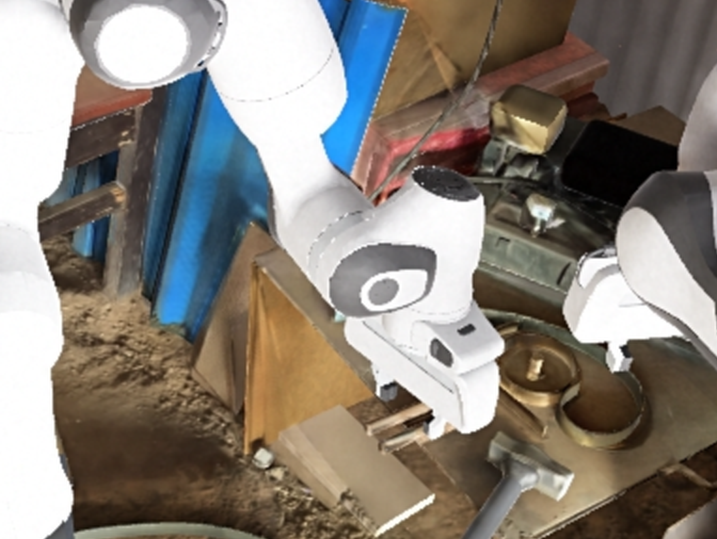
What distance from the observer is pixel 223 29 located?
1.211 m

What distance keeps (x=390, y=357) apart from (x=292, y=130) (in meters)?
0.386

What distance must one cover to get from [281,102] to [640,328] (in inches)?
13.75

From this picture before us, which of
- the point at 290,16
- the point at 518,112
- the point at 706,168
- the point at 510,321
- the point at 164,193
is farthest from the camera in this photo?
the point at 164,193

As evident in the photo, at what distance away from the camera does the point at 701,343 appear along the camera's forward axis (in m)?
1.015

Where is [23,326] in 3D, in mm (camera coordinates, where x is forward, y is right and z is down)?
(1307, -287, 49)

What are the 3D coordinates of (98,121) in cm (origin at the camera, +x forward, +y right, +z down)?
(212.3, -35.9, -20.4)

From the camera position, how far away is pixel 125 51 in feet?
3.801

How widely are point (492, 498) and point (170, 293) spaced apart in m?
0.812

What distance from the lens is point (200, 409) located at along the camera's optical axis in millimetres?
2268

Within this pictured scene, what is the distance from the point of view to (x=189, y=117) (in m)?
2.240

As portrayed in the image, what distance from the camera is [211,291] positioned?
2.294 m

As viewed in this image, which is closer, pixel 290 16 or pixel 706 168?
pixel 706 168

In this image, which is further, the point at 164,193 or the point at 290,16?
the point at 164,193

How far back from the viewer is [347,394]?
2.284 metres

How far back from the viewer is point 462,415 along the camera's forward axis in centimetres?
155.8

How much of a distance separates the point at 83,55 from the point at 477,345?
54.4 cm
